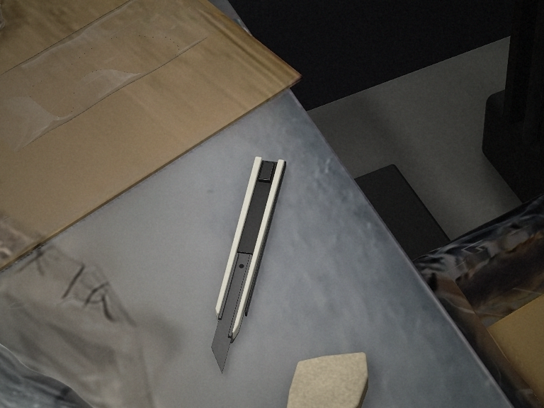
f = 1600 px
In the real scene, the trimming knife near (248, 243) and pixel (253, 165) are separated by 6 cm, point to point.
The trimming knife near (248, 243) appears at a camera distance of 98 cm.
From where the picture was taken, pixel (253, 165) is about 102 cm away.
